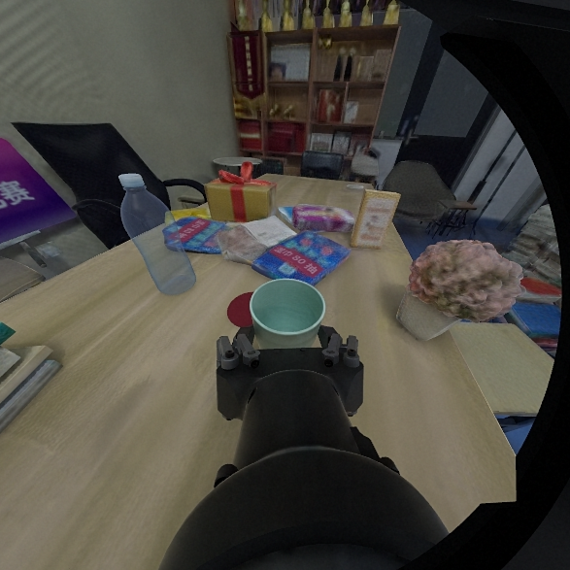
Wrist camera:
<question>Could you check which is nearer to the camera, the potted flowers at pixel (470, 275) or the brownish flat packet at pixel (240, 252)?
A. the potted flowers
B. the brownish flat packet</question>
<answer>A</answer>
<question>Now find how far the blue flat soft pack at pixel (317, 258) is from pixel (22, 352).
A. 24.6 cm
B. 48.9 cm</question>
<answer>B</answer>
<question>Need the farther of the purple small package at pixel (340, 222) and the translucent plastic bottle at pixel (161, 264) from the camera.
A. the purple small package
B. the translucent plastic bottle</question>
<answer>A</answer>
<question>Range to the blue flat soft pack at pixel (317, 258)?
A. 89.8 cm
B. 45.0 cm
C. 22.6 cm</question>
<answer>B</answer>
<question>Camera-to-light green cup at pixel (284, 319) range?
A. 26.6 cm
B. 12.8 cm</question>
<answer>A</answer>
